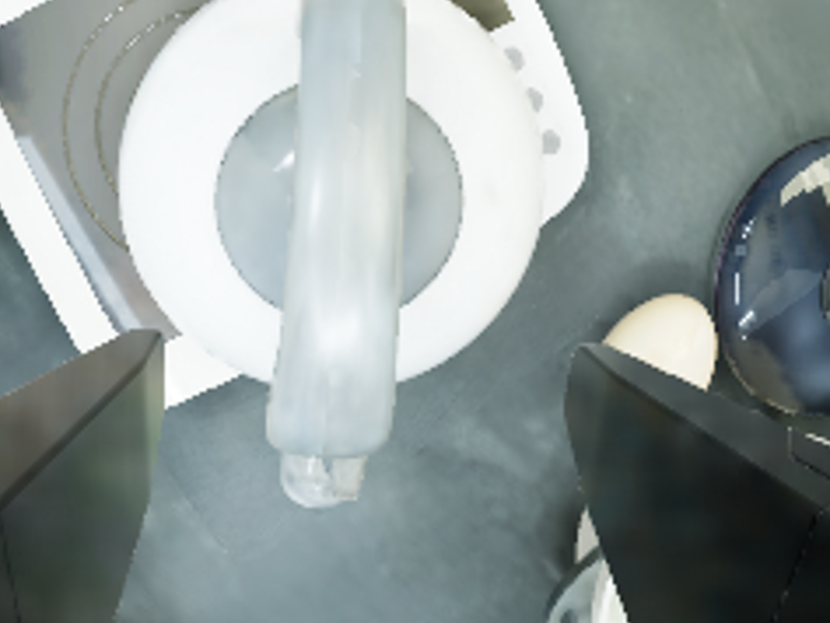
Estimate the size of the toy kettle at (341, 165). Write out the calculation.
True size ≈ 11.0 cm
Opposite edges: (201, 349), (461, 10)
Size in pixels = √((461 − 201)² + (349 − 10)²) = 427 px
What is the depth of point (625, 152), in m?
0.306
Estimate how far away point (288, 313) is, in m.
0.152
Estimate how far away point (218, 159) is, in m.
0.201
